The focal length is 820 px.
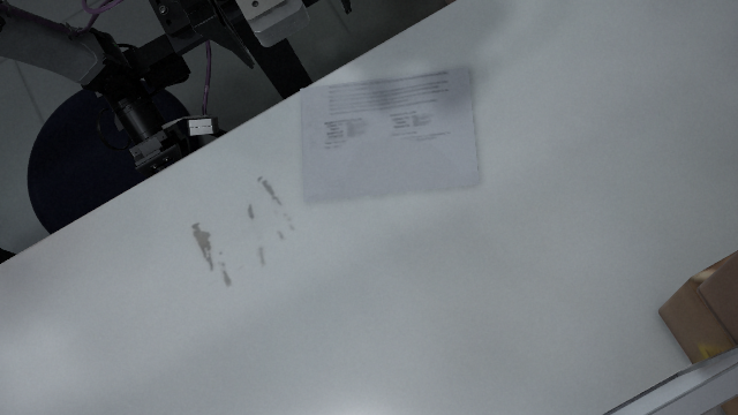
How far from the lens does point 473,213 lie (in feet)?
3.096

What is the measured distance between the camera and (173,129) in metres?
1.213

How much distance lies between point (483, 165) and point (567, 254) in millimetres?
141

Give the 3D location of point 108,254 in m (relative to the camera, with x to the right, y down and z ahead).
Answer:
(-0.322, 0.058, 1.015)

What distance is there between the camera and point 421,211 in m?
0.956

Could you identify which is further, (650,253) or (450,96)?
(450,96)

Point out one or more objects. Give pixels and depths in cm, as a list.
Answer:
- paper (354, 157): 98.7 cm

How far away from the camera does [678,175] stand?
35.92 inches

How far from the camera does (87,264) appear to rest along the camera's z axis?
1.017 meters

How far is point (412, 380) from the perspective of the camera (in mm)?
905

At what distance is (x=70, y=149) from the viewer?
140.8 cm

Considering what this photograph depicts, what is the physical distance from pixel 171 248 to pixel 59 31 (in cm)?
31.0

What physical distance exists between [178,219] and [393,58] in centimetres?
33.3

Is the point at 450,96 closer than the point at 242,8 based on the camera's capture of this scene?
No

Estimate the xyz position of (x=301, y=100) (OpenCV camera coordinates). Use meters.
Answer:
(-0.084, -0.133, 1.020)

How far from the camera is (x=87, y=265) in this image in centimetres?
101.6

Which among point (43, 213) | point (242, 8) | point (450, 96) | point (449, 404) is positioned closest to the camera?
point (242, 8)

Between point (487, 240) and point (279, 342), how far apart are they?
266mm
